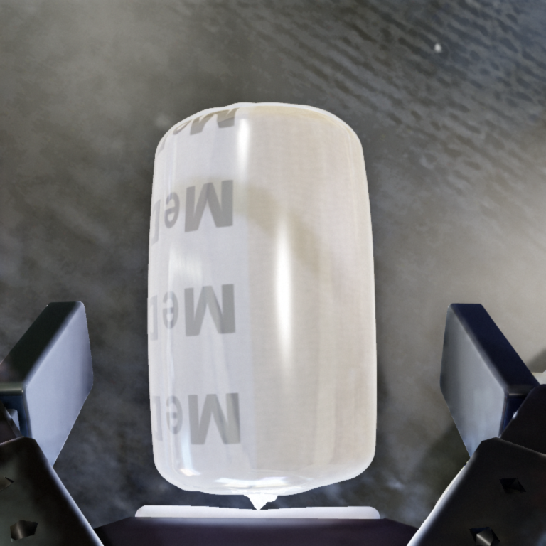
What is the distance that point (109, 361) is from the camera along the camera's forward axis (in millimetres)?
173

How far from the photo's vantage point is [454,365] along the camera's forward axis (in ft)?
0.44

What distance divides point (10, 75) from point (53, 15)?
0.86 inches

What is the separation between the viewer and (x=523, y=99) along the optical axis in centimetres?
18.5

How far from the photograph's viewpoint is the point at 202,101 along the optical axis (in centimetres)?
18.4

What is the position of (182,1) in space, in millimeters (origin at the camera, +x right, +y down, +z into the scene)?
(-26, -79, 189)

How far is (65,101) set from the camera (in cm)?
18.4

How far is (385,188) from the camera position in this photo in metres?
0.18

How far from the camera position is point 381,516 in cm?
16.8

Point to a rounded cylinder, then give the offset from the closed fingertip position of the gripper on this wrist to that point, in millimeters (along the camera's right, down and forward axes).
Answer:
(260,421), offset (0, 17, -30)

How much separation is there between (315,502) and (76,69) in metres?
0.14

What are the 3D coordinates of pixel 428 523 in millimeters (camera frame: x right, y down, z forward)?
(16, 26, 68)

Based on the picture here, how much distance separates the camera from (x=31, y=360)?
114 millimetres

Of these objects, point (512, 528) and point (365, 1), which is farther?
point (365, 1)

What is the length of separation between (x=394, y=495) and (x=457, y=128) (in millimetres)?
102

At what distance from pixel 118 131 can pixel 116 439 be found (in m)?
0.08

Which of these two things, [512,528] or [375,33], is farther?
[375,33]

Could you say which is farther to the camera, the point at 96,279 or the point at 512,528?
the point at 96,279
